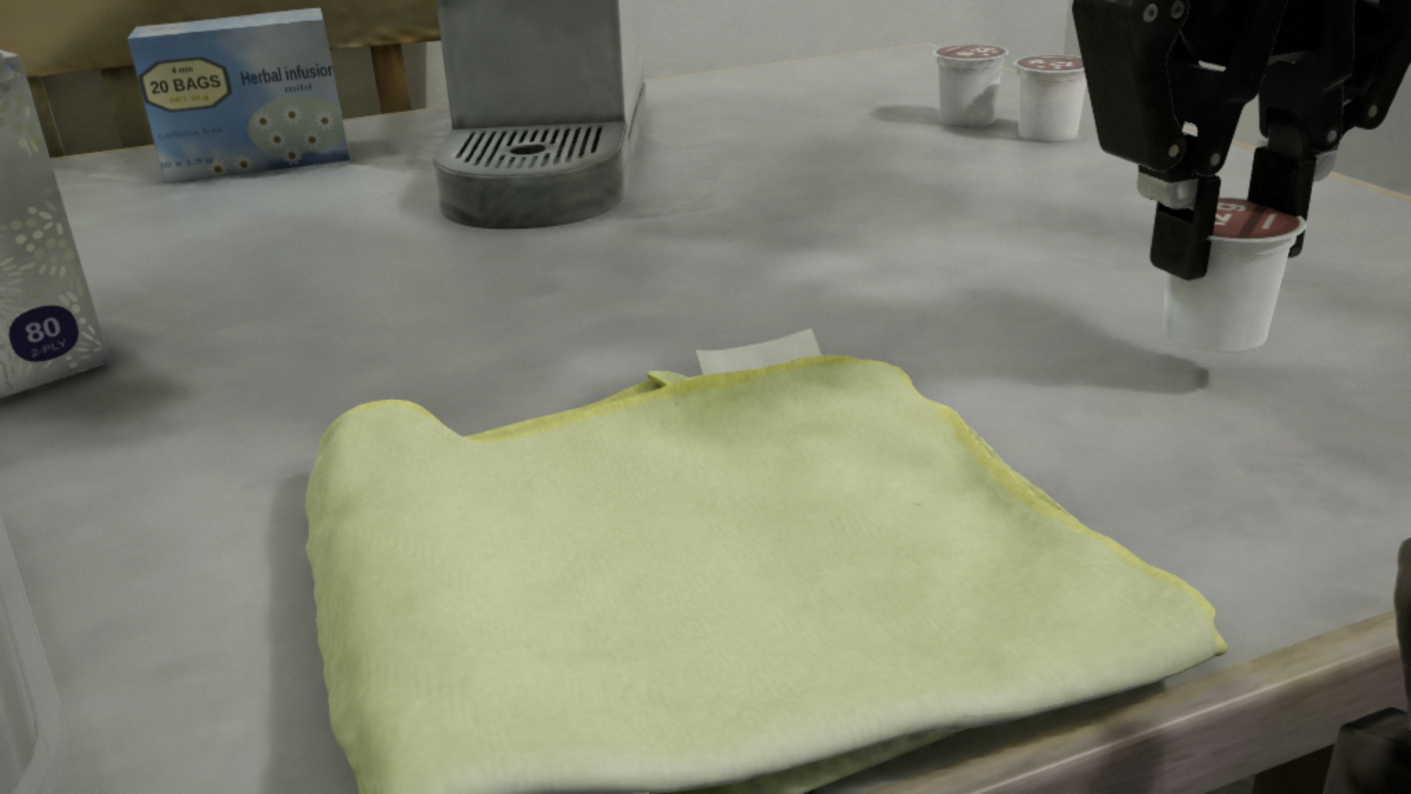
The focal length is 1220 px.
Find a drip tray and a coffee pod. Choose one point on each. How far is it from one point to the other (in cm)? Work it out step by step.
Drip tray: at (482, 195), depth ≈ 64.9 cm
Coffee pod: at (1229, 292), depth ≈ 42.7 cm
Difference across the image ≈ 31.1 cm
Depth difference = 64.9 - 42.7 = 22.2 cm
Straight-line distance = √(difference across the image² + depth difference²) = √(31.1² + 22.2²) = 38.2 cm
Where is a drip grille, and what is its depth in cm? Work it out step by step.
Pixel: (605, 149)
Opposite edges: (435, 155), (619, 146)
Apparent size = √((619 - 435)² + (155 - 146)²) = 184 px
Physical size ≈ 10.4 cm
Distance = focal length × physical size / apparent size = 1220 × 10.4 / 184 = 69.0 cm
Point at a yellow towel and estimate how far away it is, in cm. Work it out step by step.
Pixel: (864, 532)
Opposite edges: (318, 642), (1073, 516)
Apparent size = √((1073 - 318)² + (642 - 516)²) = 765 px
Physical size ≈ 21.0 cm
Distance = focal length × physical size / apparent size = 1220 × 21.0 / 765 = 33.5 cm
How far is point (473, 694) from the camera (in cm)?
26.8
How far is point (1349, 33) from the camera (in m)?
0.398
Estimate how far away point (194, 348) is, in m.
0.533
